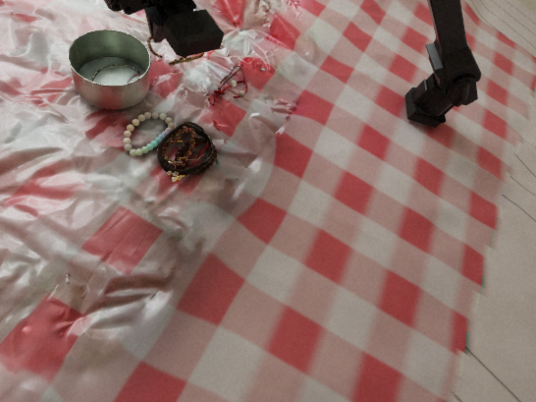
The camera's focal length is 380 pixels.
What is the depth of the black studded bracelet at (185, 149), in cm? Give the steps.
Actual size ≈ 7.9 cm
Edge pixels: (162, 167), (207, 133)
Size in the image = √((207 - 162)² + (167 - 133)²) = 56 px
Distance = focal length · actual size / size in the image = 380 · 7.9 / 56 = 53.6 cm
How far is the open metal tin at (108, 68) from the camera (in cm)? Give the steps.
Actual size ≈ 11.2 cm
Edge pixels: (108, 29), (108, 109)
Size in the image = 109 - 29 = 80 px
Distance = focal length · actual size / size in the image = 380 · 11.2 / 80 = 53.2 cm
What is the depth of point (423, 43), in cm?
84.8
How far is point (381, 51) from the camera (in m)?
0.781
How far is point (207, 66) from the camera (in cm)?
61.3
